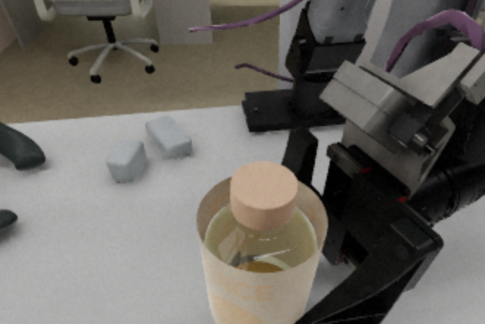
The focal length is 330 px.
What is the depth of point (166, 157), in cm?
44.3
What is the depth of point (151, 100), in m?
1.973
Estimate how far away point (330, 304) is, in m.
0.194
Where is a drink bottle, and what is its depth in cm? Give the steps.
Position in the image: (251, 285)
Endpoints: (203, 265), (316, 270)
Apparent span = √((316 - 203)² + (270 - 265)²) = 113 px
Real span ≈ 5.7 cm
Distance = focal length × real span / apparent span = 330 × 5.7 / 113 = 16.6 cm
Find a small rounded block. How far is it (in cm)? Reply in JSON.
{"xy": [161, 134], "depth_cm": 44.8}
